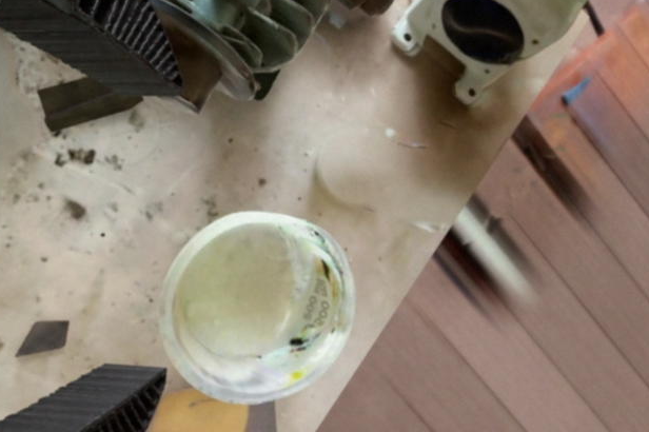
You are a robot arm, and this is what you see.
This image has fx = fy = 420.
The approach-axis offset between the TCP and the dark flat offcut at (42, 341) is 128 mm.
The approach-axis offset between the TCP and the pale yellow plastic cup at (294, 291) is 77 mm.
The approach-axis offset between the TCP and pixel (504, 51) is 187 mm.
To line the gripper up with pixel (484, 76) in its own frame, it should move 193 mm to the right and 145 mm up.
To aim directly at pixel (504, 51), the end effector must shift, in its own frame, up.
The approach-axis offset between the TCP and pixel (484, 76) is 221 mm.
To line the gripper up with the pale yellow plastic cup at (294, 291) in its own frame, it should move 40 mm to the right and 39 mm down.
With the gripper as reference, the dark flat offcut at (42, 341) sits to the left.
